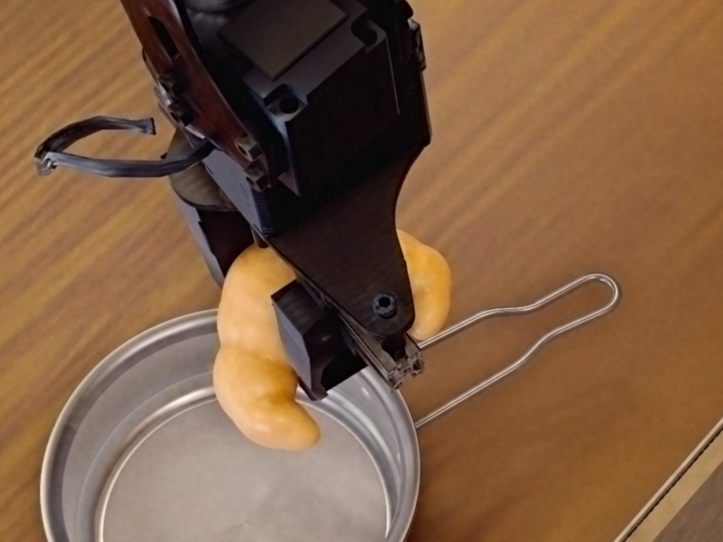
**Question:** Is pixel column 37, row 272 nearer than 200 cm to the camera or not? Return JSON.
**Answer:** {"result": true}

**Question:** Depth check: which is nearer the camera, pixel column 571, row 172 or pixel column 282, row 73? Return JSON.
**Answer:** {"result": "pixel column 282, row 73"}

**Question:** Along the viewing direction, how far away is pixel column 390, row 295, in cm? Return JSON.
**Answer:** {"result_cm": 60.7}

